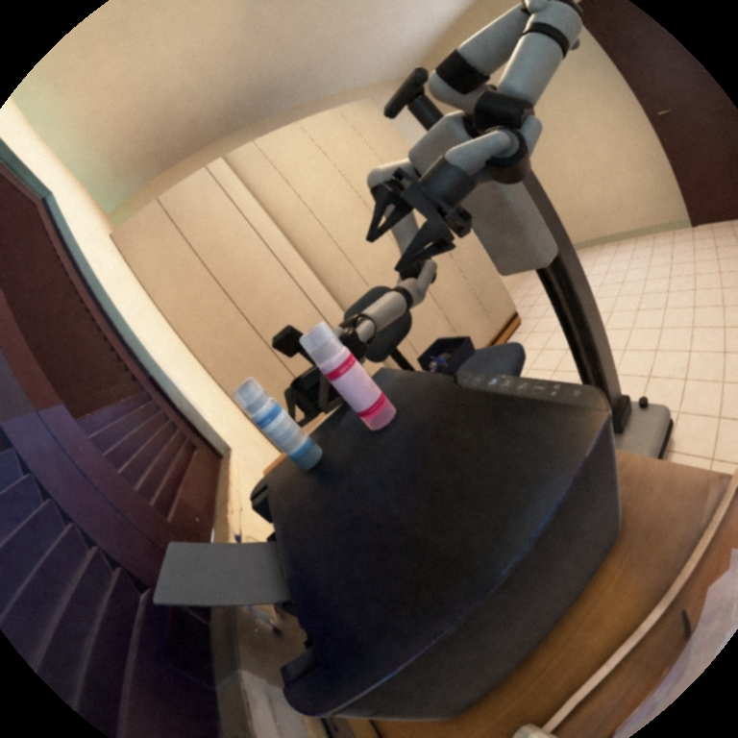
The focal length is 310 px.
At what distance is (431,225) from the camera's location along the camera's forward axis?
0.999 feet

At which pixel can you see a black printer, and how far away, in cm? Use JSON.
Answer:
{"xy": [448, 543], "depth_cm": 16.7}

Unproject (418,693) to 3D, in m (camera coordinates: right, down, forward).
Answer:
(0.032, 0.210, 0.120)

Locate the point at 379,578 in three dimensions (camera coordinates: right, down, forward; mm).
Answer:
(7, 139, 173)

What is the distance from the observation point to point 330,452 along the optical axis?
1.232 ft

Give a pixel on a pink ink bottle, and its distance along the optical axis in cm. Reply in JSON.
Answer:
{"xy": [369, 401], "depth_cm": 32.9}

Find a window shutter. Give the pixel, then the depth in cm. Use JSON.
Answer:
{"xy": [53, 374], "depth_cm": 31.7}

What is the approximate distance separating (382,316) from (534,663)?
624 mm

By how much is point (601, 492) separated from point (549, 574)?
71 mm

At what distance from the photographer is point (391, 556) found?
0.184 meters

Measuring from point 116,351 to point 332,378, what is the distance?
28.51 inches

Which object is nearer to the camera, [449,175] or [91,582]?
[91,582]

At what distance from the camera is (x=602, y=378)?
0.811m

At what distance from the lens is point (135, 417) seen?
53.8 centimetres

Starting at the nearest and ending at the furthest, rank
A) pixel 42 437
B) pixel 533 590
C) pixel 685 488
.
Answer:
pixel 533 590 < pixel 685 488 < pixel 42 437

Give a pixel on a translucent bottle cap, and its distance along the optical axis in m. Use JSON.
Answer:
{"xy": [320, 336], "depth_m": 0.307}

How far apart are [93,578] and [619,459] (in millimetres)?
583

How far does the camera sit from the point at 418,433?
0.289 meters

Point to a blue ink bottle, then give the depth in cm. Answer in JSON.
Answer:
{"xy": [286, 434], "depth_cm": 35.3}

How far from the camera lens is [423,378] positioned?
37.9 cm

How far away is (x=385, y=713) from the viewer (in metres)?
0.112

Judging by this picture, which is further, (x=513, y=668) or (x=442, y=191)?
(x=442, y=191)
